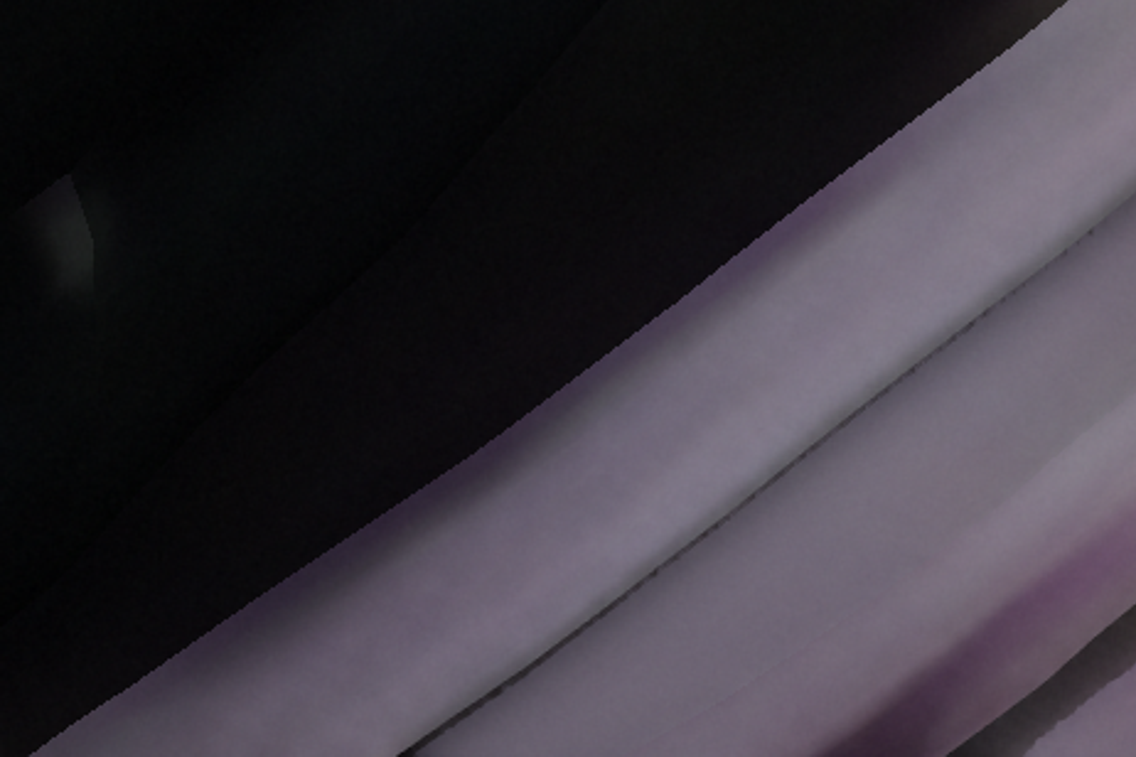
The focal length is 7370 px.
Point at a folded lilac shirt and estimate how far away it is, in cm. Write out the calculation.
Pixel: (761, 630)
Endpoints: (880, 391), (1091, 638)
Size in pixels = √((1091 − 880)² + (638 − 391)²) = 325 px
True size ≈ 2.6 cm
Distance = focal length × true size / size in pixels = 7370 × 2.6 / 325 = 59.0 cm
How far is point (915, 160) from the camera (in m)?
0.582
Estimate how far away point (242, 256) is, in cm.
55.2
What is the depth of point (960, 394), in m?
0.585
